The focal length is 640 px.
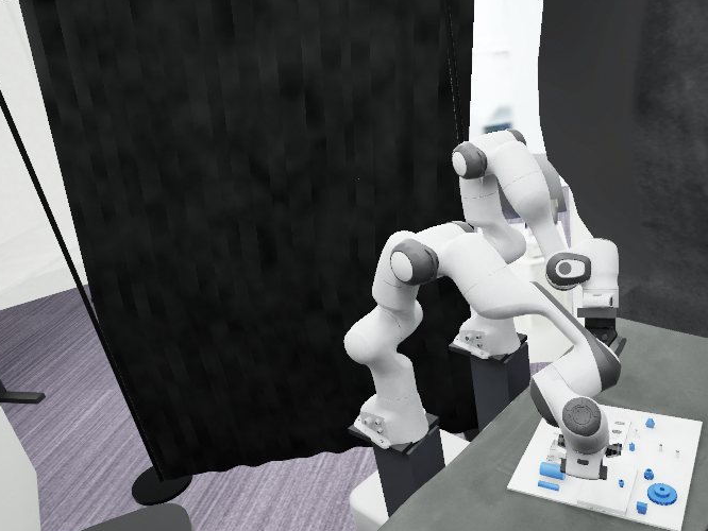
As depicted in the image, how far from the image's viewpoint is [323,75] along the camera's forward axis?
2.25 meters

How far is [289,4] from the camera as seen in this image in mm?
2176

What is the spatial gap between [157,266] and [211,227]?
26.3 centimetres

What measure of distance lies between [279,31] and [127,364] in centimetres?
147.2

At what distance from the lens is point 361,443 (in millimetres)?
2887

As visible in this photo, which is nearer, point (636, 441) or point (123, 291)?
point (636, 441)

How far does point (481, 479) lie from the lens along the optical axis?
1.57 metres

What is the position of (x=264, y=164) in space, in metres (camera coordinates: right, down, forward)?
(-0.327, -0.369, 2.389)

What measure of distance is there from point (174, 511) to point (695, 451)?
1561mm

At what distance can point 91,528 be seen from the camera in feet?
6.81

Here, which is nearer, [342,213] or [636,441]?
[636,441]

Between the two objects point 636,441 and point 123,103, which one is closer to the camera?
point 636,441

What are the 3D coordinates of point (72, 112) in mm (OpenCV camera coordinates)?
(-977, -532, 2305)

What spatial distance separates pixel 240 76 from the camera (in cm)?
225.3

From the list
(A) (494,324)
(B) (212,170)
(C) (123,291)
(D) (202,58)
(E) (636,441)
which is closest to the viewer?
(E) (636,441)

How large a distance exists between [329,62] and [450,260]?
3.858ft

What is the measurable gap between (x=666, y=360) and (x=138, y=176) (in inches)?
74.15

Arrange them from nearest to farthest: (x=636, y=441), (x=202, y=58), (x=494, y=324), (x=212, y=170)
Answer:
(x=636, y=441) → (x=494, y=324) → (x=202, y=58) → (x=212, y=170)

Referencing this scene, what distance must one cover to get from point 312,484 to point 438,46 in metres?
1.84

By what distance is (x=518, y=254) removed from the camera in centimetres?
196.2

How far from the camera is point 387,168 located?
2379 mm

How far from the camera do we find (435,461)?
5.944 feet

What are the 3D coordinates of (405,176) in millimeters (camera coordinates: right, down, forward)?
(192, -328, 2398)
